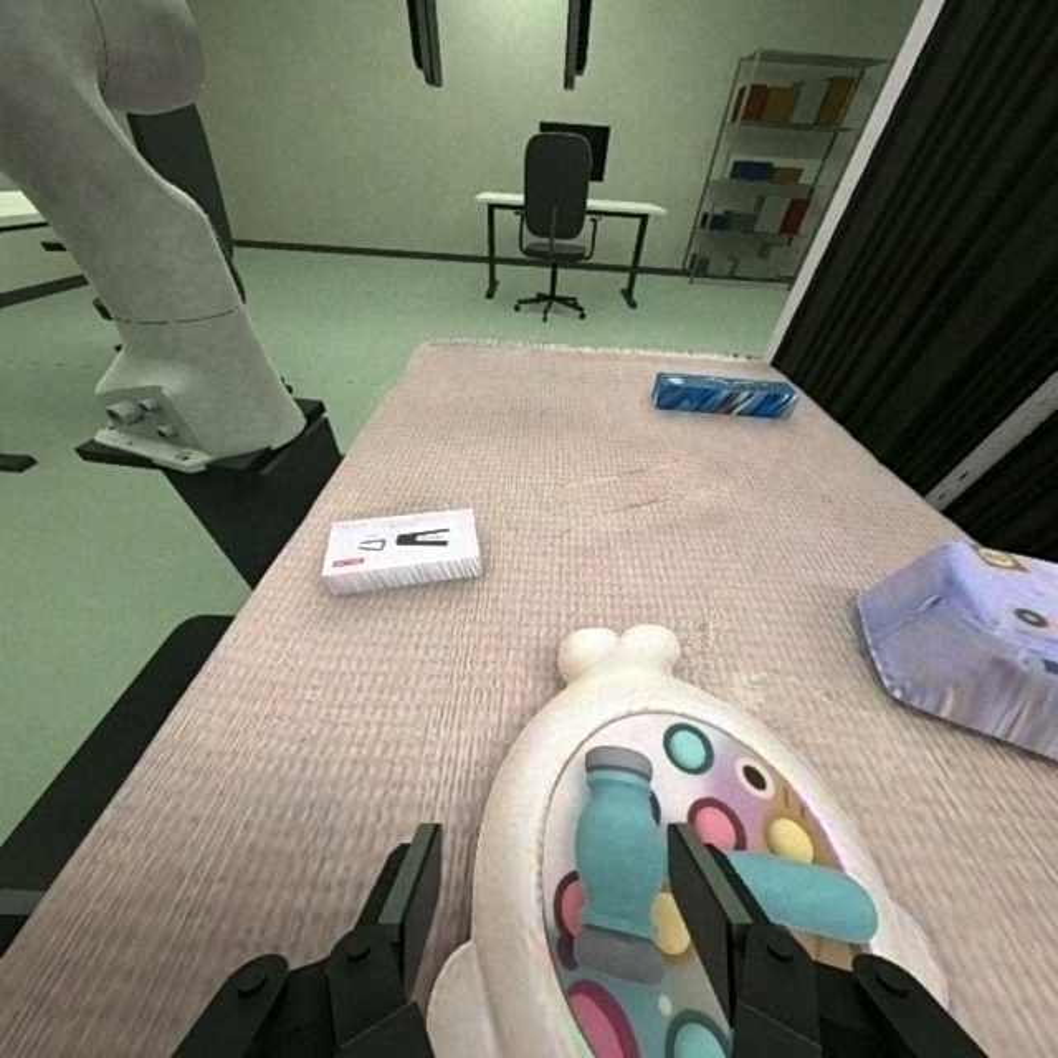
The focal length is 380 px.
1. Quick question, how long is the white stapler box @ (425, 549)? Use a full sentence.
In the real world, the longest dimension of the white stapler box @ (425, 549) is about 0.125 meters.
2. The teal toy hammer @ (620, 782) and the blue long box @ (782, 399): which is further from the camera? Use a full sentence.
Comparing the blue long box @ (782, 399) and the teal toy hammer @ (620, 782), the more distant object is the blue long box.
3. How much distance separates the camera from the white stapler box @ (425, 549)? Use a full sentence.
Seen from the camera, the white stapler box @ (425, 549) lies at a depth of 0.328 meters.
